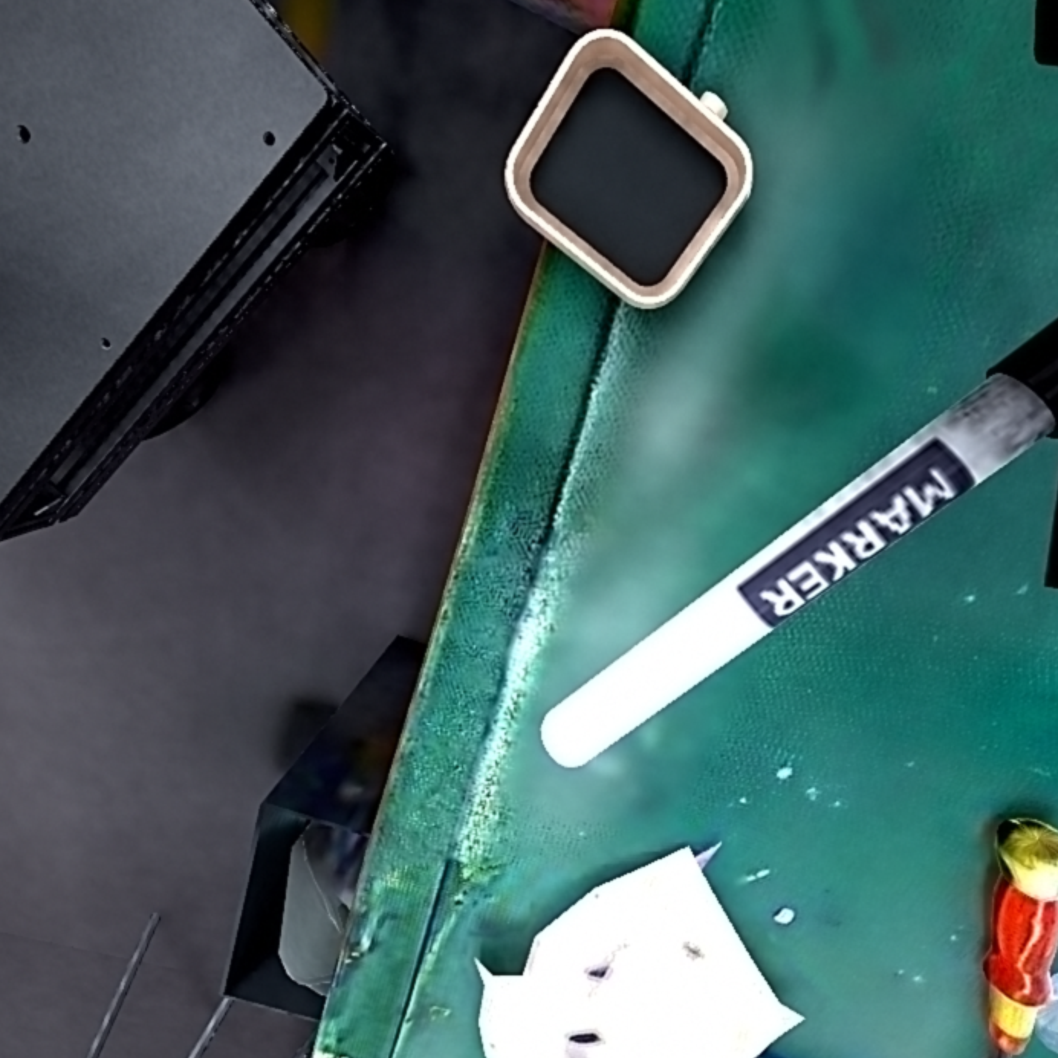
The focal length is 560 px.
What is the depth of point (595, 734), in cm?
11.1
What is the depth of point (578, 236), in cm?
12.4
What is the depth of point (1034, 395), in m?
0.083
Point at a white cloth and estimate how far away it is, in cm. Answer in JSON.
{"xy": [652, 996], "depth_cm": 18.4}
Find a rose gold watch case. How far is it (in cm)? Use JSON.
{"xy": [671, 173], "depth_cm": 11.9}
